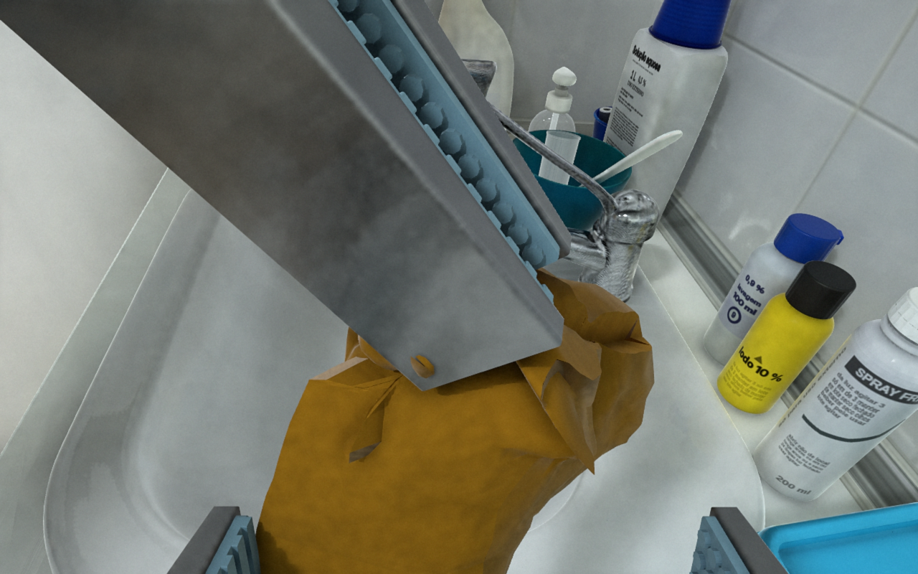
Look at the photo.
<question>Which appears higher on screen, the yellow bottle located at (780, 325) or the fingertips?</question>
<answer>In the image, the yellow bottle located at (780, 325) appears higher than the fingertips.</answer>
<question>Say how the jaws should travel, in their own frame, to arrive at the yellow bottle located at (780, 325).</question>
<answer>Shift 22.6 centimeters to the right, 7.1 centimeters down and 25.0 centimeters forward.</answer>
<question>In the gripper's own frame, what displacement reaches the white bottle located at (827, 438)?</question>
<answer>Measured from the fingertips in the end effector's frame, the white bottle located at (827, 438) lies 22.9 centimeters to the right, 11.9 centimeters down and 18.5 centimeters forward.</answer>
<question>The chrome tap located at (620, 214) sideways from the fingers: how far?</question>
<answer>Maybe 12.9 centimeters to the right.</answer>
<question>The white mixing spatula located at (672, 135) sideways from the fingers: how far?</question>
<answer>Maybe 16.4 centimeters to the right.</answer>
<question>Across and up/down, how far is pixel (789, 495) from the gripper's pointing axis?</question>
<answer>The sideways and vertical offset from the gripper's axis to pixel (789, 495) is 22.9 centimeters to the right and 18.0 centimeters down.</answer>
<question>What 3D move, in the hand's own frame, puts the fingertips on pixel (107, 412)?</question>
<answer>The fingertips will meet pixel (107, 412) after a gripper-frame move of 23.6 centimeters to the left, 11.4 centimeters down and 20.6 centimeters forward.</answer>
